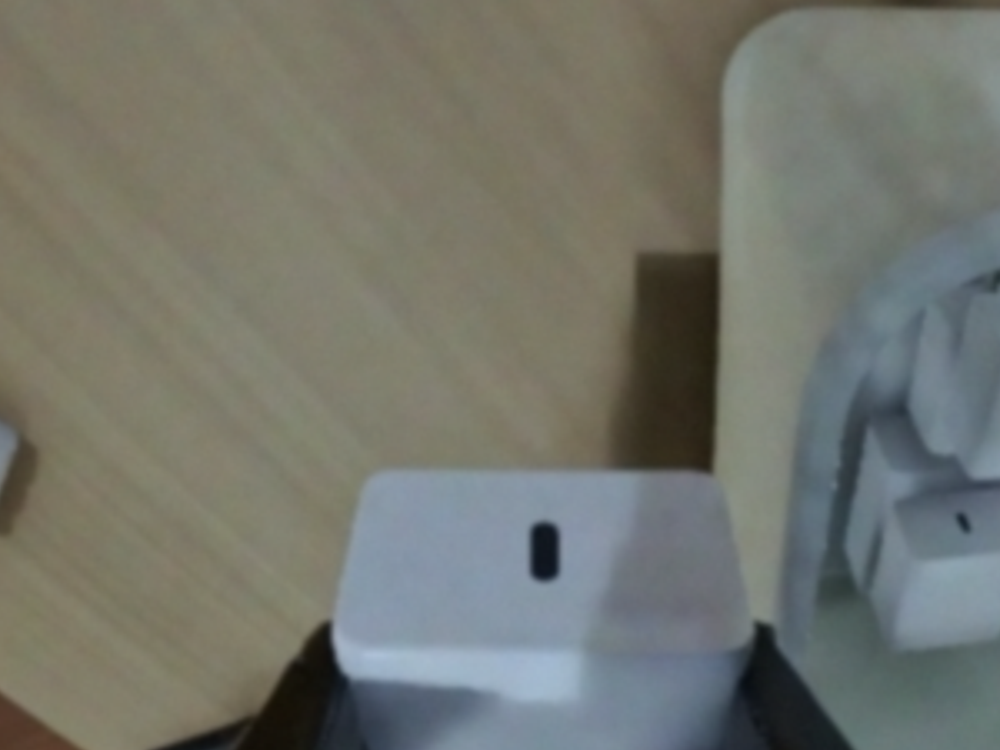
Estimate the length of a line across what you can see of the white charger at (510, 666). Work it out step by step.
True size ≈ 3.7 cm
Opposite edges: (340, 666), (745, 666)
Size in the image = 745 − 340 = 405 px
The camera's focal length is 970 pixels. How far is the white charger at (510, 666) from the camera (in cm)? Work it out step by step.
Depth = focal length × true size ÷ size in the image = 970 × 3.7 ÷ 405 = 8.9 cm
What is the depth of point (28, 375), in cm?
28.9
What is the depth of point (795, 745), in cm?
7.5
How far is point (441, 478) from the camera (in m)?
0.10
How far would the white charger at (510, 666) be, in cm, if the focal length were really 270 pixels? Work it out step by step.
Depth = focal length × true size ÷ size in the image = 270 × 3.7 ÷ 405 = 2.5 cm
